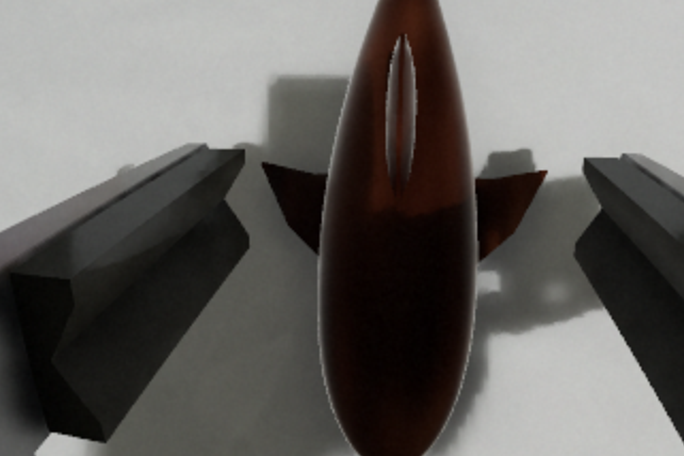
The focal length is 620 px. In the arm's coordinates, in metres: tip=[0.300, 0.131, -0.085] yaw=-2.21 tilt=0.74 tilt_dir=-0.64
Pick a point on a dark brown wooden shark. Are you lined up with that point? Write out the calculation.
Dark brown wooden shark: pixel (397, 163)
Spot straight below the gripper: (412, 216)
Gap right in the image ≈ -0.003 m
Gap up in the image ≈ 0.009 m
Image right, in the arm's axes = (cos(yaw), sin(yaw)) = (cos(-2.21), sin(-2.21)) = (-0.597, -0.803)
Image up, in the arm's axes = (-sin(yaw), cos(yaw)) = (0.803, -0.597)
Move = gap right × image right + gap up × image up = -0.003 × (-0.597, -0.803) + 0.009 × (0.803, -0.597) = (0.009, -0.003) m
New position = tip + move = (0.300, 0.131) + (0.009, -0.003) = (0.309, 0.128) m
Length of the move = √(0.009² + (-0.003)²) = 0.009 m
Lined up (within 0.02 m)? 0.009 < 0.02, so yes
